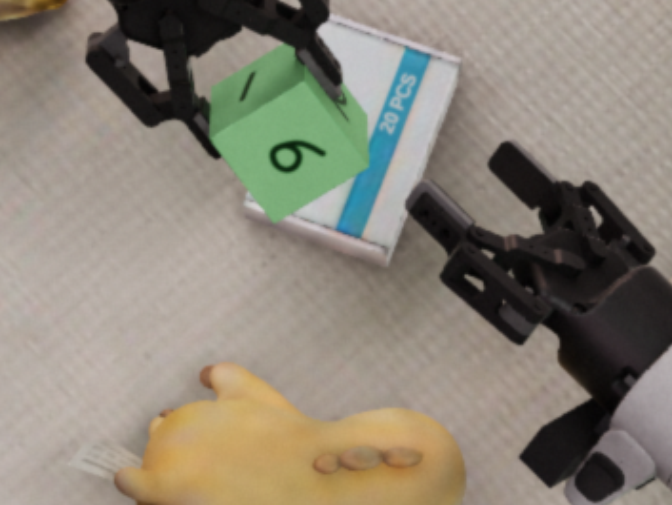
Q: Camera distance of the yellow plush toy seen at (244, 475)? (in m)
A: 2.85 metres
Q: How far does the green cube seen at (292, 164) lie from the point of view of this shot? (in m)
A: 2.82 metres
Q: Please report the distance between the lens and the surface at (124, 37). (in m)
A: 2.82 metres
